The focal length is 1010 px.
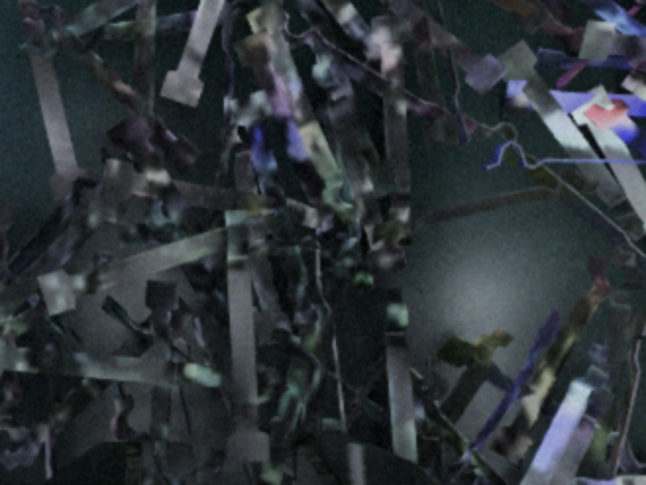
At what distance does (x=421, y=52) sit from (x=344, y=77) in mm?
13

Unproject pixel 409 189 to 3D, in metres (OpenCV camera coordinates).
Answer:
(0.011, -0.007, 0.142)

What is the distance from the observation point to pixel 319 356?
0.451ft

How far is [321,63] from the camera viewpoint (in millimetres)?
139

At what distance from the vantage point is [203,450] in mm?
138

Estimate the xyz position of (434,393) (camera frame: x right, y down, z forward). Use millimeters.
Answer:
(14, 20, 137)

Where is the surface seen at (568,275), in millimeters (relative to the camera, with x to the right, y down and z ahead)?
(34, 5, 149)

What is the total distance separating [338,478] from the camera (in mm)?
87

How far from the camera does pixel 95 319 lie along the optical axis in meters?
0.14

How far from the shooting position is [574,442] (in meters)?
0.14

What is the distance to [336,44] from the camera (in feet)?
0.48

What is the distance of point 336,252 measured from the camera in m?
0.14

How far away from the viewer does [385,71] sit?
0.14 metres
